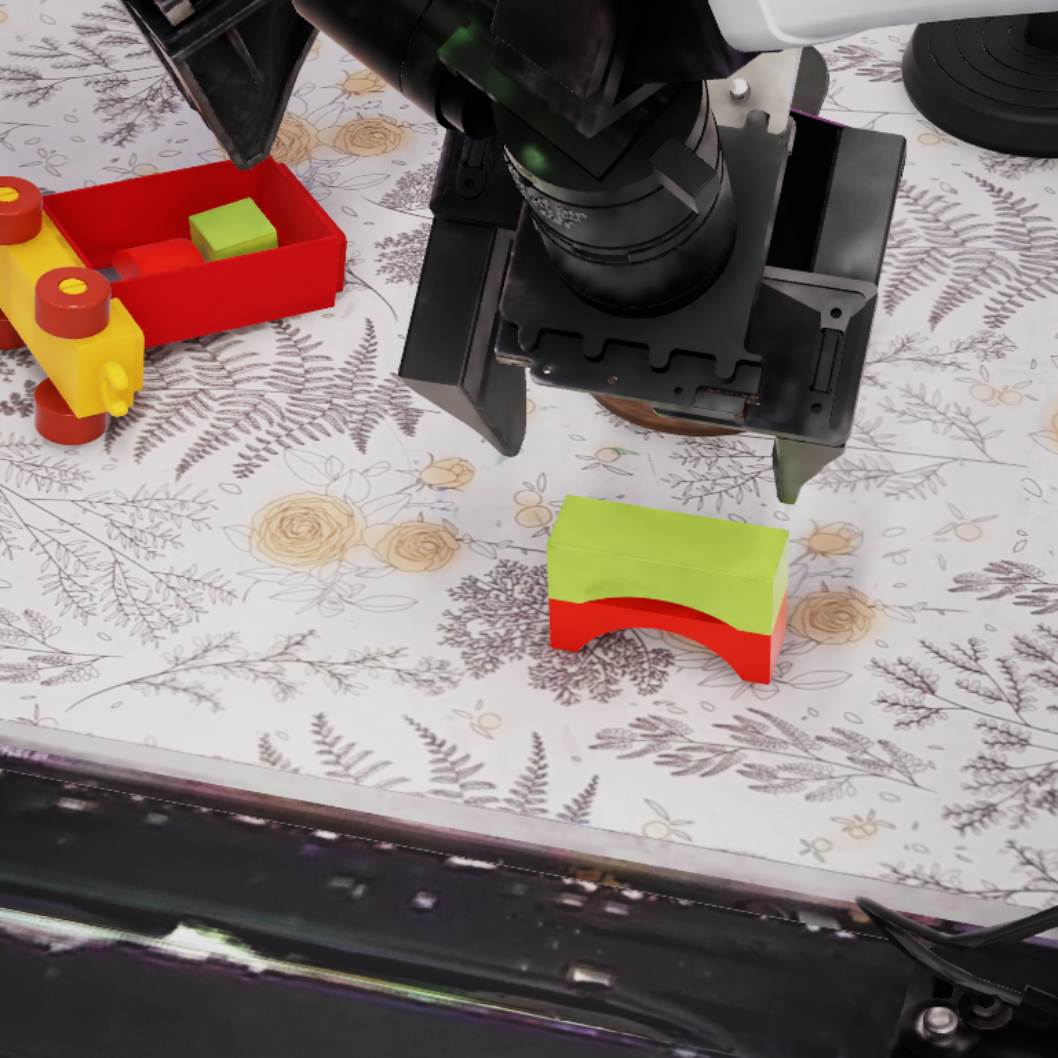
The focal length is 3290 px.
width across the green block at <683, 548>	1.2 in
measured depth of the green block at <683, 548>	42.2 in
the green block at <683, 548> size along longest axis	3.1 in
